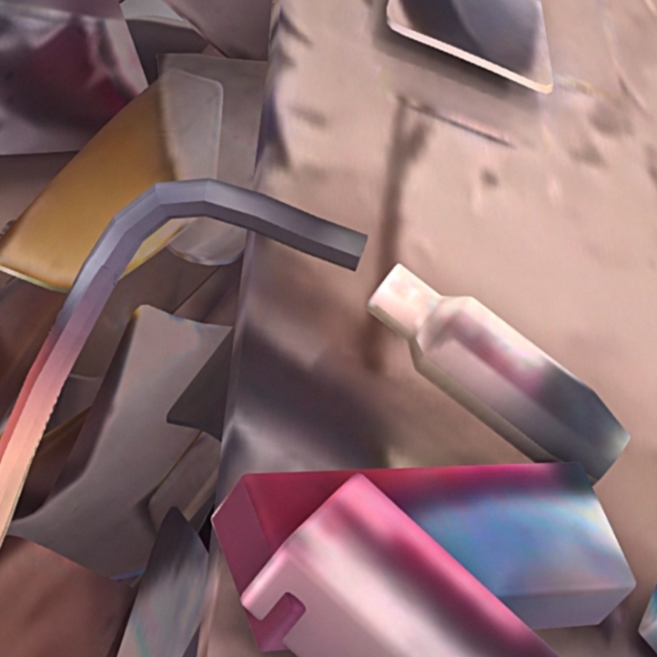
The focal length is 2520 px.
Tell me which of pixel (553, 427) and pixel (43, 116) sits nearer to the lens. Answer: pixel (553, 427)
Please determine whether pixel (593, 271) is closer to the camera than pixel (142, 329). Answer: yes
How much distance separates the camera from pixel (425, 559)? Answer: 18.8 inches
